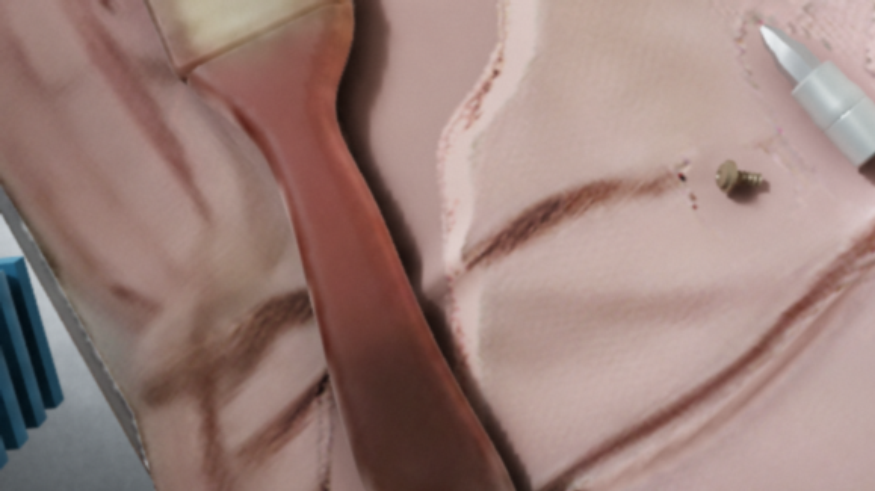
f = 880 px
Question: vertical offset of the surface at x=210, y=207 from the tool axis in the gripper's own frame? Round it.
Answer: down: 2 centimeters

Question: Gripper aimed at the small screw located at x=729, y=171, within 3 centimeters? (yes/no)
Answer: no

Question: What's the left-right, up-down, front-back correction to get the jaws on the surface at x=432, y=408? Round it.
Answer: left: 1 centimeter, down: 5 centimeters and forward: 7 centimeters

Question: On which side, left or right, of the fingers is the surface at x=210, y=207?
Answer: left

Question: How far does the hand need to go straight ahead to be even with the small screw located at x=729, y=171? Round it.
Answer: about 8 centimeters

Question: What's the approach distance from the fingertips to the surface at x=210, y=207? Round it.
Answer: about 10 centimeters

